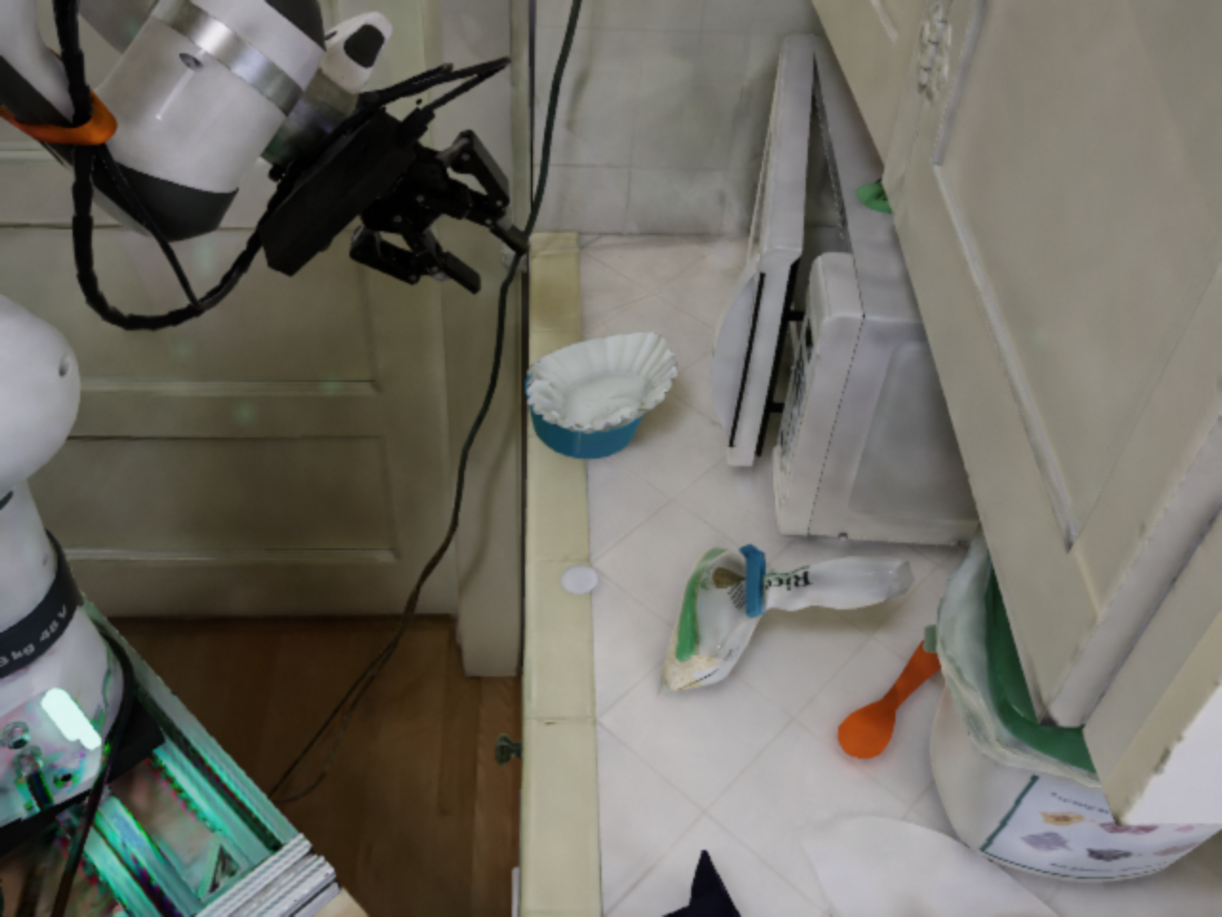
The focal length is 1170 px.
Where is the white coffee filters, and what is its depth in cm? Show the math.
Position in the image: (596, 390)
Edges: (531, 396), (675, 372)
Size in the image = sqrt((675 - 531)^2 + (396 - 372)^2) = 146 px
Physical size: about 13.3 cm
Depth = focal length * physical size / size in the image = 1170 * 13.3 / 146 = 106.6 cm
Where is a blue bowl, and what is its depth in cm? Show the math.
Position in the image: (606, 442)
Edges: (534, 430), (631, 438)
Size in the image = sqrt((631 - 534)^2 + (438 - 430)^2) = 97 px
Physical size: about 9.0 cm
Depth = focal length * physical size / size in the image = 1170 * 9.0 / 97 = 108.6 cm
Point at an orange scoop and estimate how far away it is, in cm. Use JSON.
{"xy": [862, 725], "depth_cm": 90.5}
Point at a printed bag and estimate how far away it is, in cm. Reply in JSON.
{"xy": [701, 623], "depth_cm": 91.1}
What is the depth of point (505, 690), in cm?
197.2
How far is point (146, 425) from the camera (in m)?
1.713
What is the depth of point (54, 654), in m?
0.775
